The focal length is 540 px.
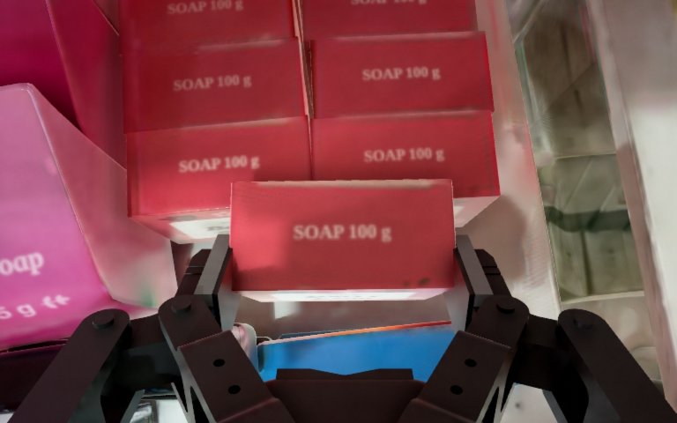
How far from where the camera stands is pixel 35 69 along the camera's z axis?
179 millimetres

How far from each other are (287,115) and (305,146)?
0.01 metres

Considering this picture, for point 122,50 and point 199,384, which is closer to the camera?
point 199,384

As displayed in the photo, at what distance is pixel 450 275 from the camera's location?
169 millimetres

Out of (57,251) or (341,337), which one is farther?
(341,337)

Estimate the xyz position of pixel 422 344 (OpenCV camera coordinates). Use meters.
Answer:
(0.032, 0.051, 0.209)

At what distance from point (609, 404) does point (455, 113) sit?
128 millimetres

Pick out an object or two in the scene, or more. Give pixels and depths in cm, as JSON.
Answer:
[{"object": "red carton", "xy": [332, 238], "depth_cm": 17.2}]

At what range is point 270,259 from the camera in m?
0.17

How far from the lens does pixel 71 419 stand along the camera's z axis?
111 millimetres

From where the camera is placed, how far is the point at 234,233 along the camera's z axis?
0.17 meters

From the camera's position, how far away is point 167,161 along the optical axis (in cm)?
21.0

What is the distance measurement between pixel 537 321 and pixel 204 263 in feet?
0.33

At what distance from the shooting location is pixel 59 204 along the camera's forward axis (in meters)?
0.17

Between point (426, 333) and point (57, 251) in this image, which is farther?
point (426, 333)

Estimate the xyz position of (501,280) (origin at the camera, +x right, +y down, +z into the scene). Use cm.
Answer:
(4.8, 2.1, 16.2)

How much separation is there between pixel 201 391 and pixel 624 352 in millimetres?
96

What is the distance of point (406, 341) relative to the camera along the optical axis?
21.2 centimetres
